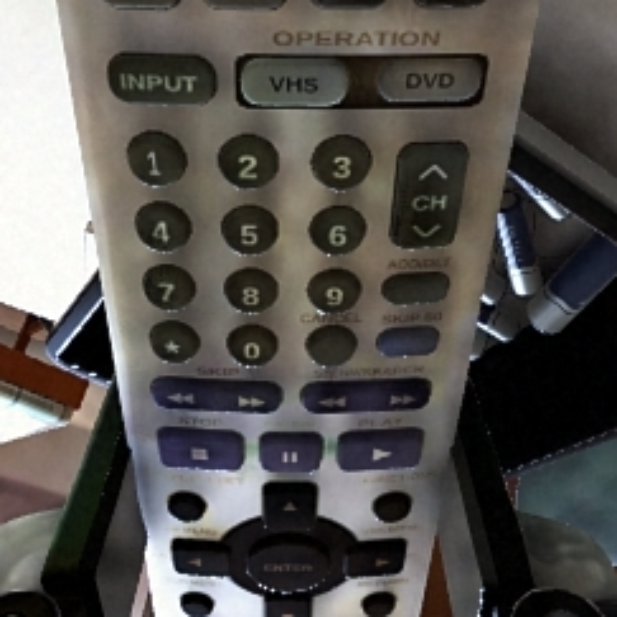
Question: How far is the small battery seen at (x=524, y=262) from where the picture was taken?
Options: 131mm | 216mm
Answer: 216mm

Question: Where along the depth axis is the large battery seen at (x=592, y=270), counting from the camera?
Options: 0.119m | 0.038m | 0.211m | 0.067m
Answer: 0.211m

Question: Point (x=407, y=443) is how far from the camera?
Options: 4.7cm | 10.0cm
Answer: 10.0cm

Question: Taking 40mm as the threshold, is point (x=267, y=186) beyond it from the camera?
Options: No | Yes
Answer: Yes

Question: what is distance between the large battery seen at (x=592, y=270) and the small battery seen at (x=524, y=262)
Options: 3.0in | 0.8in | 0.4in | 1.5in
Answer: 0.8in

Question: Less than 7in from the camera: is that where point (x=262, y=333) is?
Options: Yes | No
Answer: Yes

